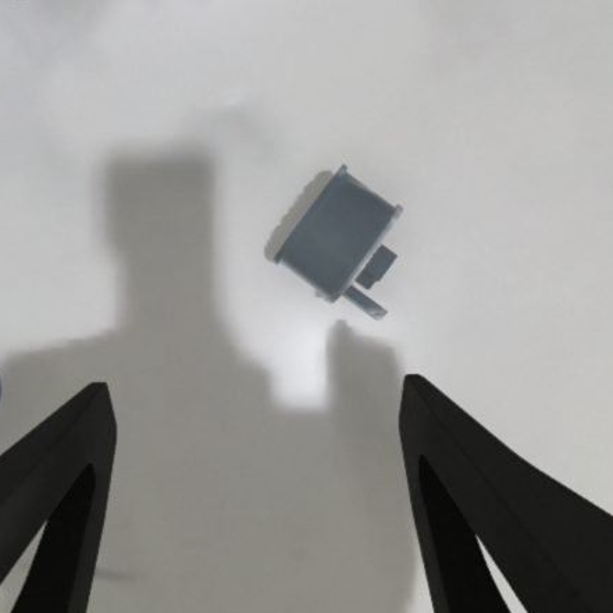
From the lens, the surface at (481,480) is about 2.9 in away.
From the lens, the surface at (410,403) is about 4.2 in away.
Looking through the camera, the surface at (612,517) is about 2.6 in away.
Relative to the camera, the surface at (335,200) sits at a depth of 5.4 in.
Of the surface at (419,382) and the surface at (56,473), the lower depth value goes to the surface at (56,473).
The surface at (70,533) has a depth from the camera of 3.7 in.
